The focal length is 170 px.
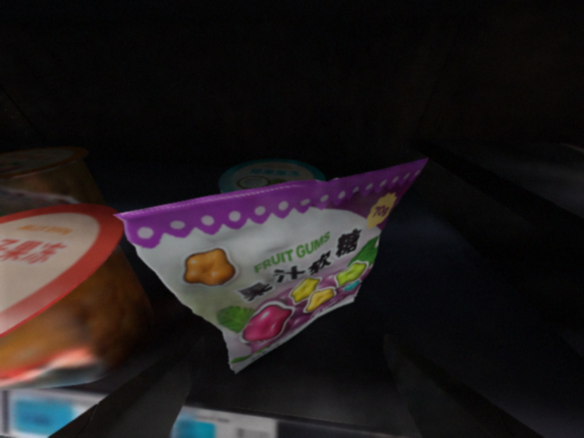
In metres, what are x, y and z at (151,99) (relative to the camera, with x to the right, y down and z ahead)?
(-0.251, -0.214, 0.307)

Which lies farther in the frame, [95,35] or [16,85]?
[16,85]

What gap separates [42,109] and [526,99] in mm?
852

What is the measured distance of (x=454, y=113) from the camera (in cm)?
28.5

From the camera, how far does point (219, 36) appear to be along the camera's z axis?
0.250 meters

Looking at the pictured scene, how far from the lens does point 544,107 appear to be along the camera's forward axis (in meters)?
0.270

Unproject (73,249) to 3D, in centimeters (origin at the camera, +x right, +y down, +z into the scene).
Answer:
(-9.9, 1.4, 7.7)

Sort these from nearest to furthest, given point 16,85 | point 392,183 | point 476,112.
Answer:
1. point 392,183
2. point 476,112
3. point 16,85

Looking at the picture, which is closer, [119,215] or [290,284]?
[119,215]

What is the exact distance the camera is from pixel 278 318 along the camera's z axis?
9.0 centimetres

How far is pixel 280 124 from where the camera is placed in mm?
315

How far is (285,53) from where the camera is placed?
10.05 inches

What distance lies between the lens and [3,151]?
15.54 inches

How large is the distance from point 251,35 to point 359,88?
0.587 feet

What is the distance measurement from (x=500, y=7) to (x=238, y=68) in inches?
13.81

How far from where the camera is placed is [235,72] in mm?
274

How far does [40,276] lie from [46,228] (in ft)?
0.123
